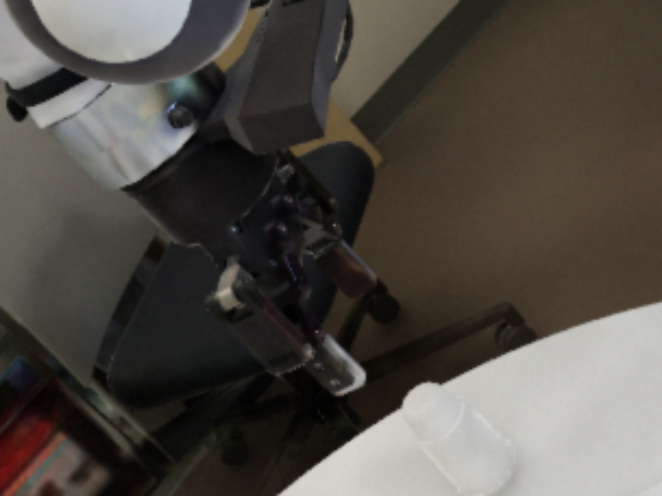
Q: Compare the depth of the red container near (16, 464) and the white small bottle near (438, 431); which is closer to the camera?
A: the white small bottle
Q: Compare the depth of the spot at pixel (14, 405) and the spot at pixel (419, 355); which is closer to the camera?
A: the spot at pixel (419, 355)
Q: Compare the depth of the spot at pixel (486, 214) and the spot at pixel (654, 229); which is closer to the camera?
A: the spot at pixel (654, 229)
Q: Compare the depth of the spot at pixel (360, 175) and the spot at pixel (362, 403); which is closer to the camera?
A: the spot at pixel (360, 175)
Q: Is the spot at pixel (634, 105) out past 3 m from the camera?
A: nope
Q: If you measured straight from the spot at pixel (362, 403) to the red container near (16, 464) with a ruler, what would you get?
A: roughly 0.69 m
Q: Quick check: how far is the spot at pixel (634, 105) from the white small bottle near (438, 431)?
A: roughly 1.76 m
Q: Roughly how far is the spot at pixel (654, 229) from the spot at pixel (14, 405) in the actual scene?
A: roughly 1.31 m
